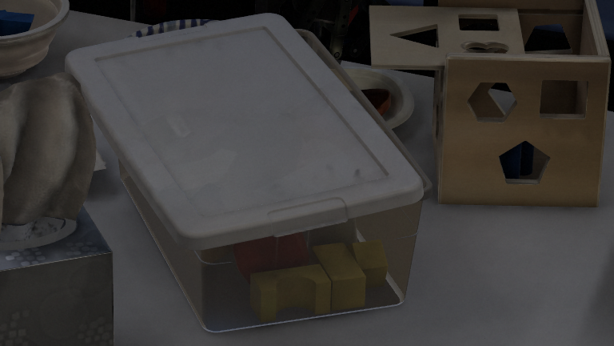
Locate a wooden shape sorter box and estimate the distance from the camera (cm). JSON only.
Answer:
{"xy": [471, 118], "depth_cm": 208.9}

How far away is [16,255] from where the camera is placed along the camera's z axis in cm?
177.3

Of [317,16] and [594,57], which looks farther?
[317,16]

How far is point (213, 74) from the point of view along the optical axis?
2060mm

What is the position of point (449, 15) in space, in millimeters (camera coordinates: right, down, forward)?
(126, -139, 2168)

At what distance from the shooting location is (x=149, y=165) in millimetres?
1924

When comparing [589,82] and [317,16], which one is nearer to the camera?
[589,82]

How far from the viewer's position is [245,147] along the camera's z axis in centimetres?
195.1

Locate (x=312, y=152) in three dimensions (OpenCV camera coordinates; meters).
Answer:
(0.005, -0.016, 1.942)

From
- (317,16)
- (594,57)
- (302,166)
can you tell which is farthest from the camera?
(317,16)

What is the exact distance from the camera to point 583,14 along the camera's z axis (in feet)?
7.17

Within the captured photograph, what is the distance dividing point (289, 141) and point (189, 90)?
12.2 centimetres

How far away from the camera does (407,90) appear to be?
229.2cm

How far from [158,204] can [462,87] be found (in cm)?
33.1

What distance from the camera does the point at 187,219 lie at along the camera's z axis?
1.85 m

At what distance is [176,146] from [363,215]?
175mm

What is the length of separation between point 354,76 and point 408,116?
99 millimetres

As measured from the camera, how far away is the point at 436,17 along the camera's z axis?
2164 mm
